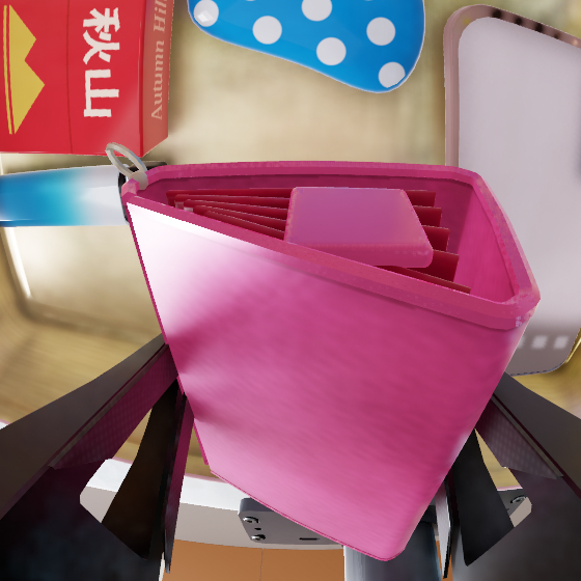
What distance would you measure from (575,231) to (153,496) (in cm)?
15.9

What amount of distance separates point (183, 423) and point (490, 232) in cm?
8.1

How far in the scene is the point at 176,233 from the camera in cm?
6.1

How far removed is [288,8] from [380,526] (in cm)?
13.0

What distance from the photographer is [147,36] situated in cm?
8.6

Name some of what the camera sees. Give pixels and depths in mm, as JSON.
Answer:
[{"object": "pink wallet", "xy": [327, 414], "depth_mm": 66}, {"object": "blue gradient stick", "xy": [45, 197], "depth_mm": 124}, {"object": "red cigarette pack", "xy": [36, 60], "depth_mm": 86}]

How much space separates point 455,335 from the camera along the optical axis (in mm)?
43

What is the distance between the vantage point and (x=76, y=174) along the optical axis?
0.396 ft

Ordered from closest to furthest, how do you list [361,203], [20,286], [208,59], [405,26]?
[361,203] → [405,26] → [208,59] → [20,286]

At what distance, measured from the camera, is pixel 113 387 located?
69 mm

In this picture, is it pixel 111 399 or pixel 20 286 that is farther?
pixel 20 286

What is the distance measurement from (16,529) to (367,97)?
13.1 centimetres

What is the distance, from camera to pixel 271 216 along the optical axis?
68mm

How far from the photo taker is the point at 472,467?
0.08 meters

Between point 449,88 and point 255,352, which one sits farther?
point 449,88

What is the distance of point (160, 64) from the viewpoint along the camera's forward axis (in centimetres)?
10.0

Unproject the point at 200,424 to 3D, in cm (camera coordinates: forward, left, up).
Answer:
(10.3, 2.4, -3.7)

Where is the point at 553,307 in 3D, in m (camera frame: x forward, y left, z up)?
(0.141, -0.109, -0.009)
